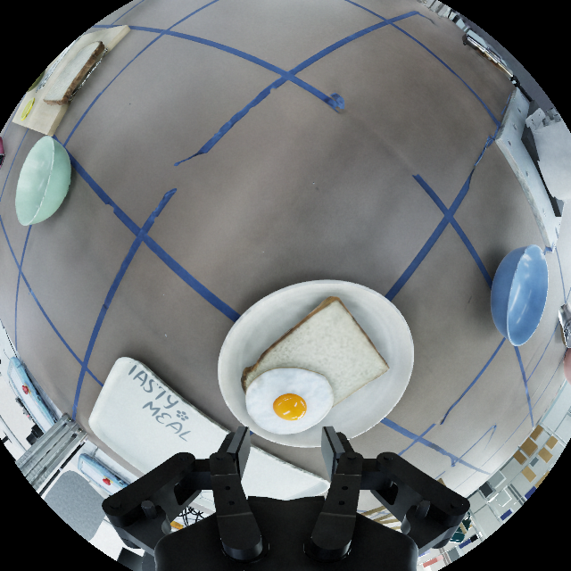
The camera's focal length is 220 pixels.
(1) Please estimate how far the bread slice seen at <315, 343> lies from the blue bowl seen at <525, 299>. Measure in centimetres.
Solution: My estimate is 34.1 centimetres.
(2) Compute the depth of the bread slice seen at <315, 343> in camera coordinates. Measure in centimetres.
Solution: Approximately 20.0 centimetres.
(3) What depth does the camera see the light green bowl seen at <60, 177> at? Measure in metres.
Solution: Roughly 0.143 metres from the viewpoint.
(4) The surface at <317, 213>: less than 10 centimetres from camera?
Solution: no
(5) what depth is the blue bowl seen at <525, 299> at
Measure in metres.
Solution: I'd estimate 0.196 metres.
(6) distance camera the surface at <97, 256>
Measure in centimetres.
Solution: 20.1 centimetres or so.
